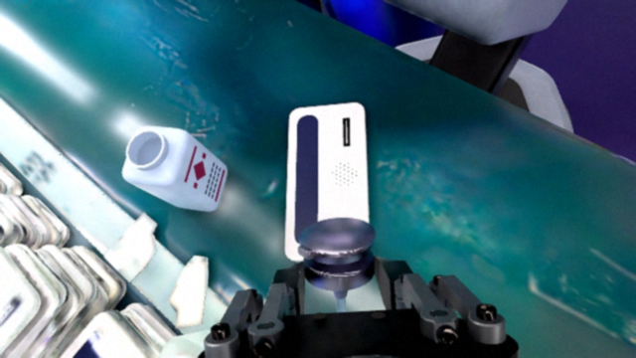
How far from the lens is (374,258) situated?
0.731ft

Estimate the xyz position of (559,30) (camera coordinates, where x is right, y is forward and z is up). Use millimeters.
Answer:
(743, 1227, 456)

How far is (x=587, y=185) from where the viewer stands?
34.8 centimetres

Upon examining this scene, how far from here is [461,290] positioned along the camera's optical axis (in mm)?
135

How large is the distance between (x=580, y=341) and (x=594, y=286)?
1.77 inches

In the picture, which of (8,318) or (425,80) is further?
(425,80)

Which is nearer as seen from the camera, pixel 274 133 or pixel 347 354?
pixel 347 354

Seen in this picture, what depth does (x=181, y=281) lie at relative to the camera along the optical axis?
383 mm

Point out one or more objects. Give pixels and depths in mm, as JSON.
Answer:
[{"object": "white rail", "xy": [31, 148], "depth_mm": 478}, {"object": "silver cap", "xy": [331, 256], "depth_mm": 202}, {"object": "white paper scrap", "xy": [193, 294], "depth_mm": 376}]

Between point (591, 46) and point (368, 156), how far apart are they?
1.162 meters

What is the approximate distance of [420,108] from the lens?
1.324ft

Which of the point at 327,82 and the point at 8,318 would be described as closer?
the point at 8,318

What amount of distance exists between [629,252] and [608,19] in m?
1.208

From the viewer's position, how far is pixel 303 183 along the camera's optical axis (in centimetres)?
39.3

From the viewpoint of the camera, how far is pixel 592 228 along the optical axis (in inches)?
13.23

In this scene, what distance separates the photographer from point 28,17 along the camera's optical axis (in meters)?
0.573

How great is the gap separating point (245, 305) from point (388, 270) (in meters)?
0.073

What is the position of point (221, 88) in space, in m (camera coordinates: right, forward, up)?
(-0.112, 0.463, 0.105)
